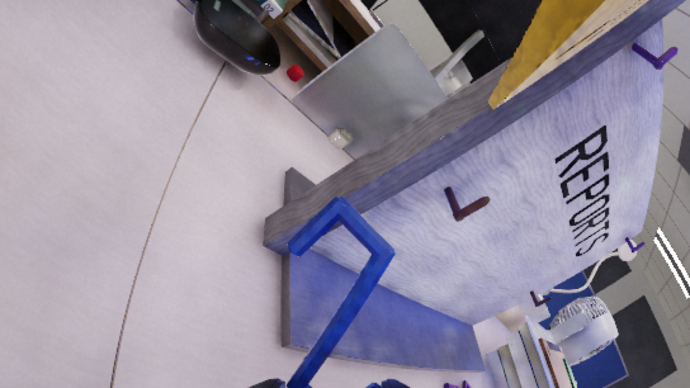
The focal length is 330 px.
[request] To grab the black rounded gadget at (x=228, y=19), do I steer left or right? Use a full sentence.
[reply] To center on the black rounded gadget at (x=228, y=19), the arm must translate left.
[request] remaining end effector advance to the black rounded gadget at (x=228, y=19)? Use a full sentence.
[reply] The approach depth from the fingertips to the black rounded gadget at (x=228, y=19) is about 22 cm.
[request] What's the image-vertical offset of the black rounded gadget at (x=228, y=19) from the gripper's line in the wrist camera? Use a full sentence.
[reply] Seen from the wrist camera, the black rounded gadget at (x=228, y=19) sits off the gripper axis vertically, at 20 cm up.
